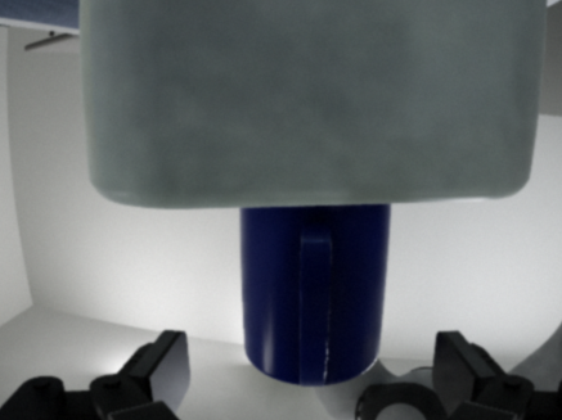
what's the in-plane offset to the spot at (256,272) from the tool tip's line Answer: Move the gripper 2.3 centimeters left and 1.8 centimeters up.
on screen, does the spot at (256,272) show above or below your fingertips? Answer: In the photo, the spot at (256,272) is above the fingertips.
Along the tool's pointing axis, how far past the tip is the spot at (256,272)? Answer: About 4.1 centimeters.
